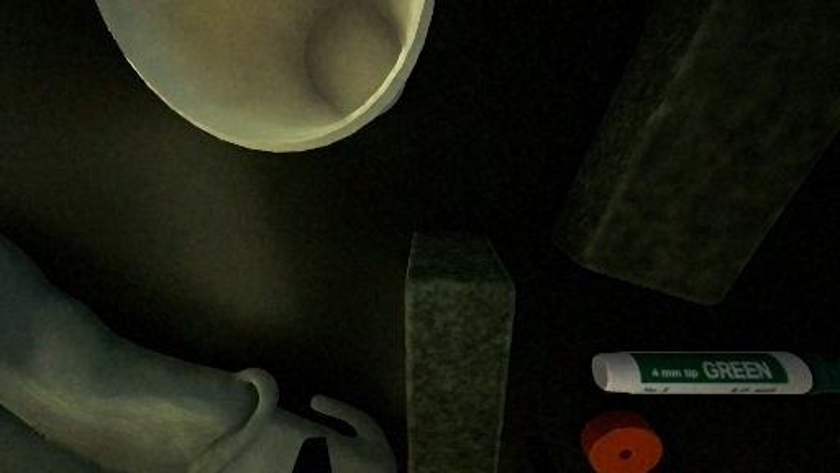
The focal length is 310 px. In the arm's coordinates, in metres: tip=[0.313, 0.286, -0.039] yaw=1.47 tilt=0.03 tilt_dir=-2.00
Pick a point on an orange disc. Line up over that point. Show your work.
Orange disc: pixel (622, 429)
Spot straight below the gripper: (425, 348)
Offset right in the picture ≈ 0.095 m
Offset up in the picture ≈ -0.035 m
Picture right, in the arm's axes = (cos(yaw), sin(yaw)) = (cos(1.47), sin(1.47)) = (0.101, 0.995)
Picture up, in the arm's axes = (-sin(yaw), cos(yaw)) = (-0.995, 0.101)
Move = offset right * picture right + offset up * picture up = 0.095 * (0.101, 0.995) + (-0.035) * (-0.995, 0.101) = (0.044, 0.091) m
New position = tip + move = (0.313, 0.286) + (0.044, 0.091) = (0.357, 0.377) m
Distance to move = sqrt(0.044^2 + 0.091^2) = 0.101 m
Lined up already (within 0.02 m)? 0.101 >= 0.02, so no
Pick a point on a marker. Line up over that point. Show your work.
Marker: pixel (658, 376)
Spot straight below the gripper: (425, 348)
Offset right in the picture ≈ 0.099 m
Offset up in the picture ≈ 0.001 m
Picture right, in the arm's axes = (cos(yaw), sin(yaw)) = (cos(1.47), sin(1.47)) = (0.101, 0.995)
Picture up, in the arm's axes = (-sin(yaw), cos(yaw)) = (-0.995, 0.101)
Move = offset right * picture right + offset up * picture up = 0.099 * (0.101, 0.995) + 0.001 * (-0.995, 0.101) = (0.009, 0.099) m
New position = tip + move = (0.313, 0.286) + (0.009, 0.099) = (0.322, 0.385) m
Distance to move = sqrt(0.009^2 + 0.099^2) = 0.099 m
Lined up already (within 0.02 m)? 0.099 >= 0.02, so no
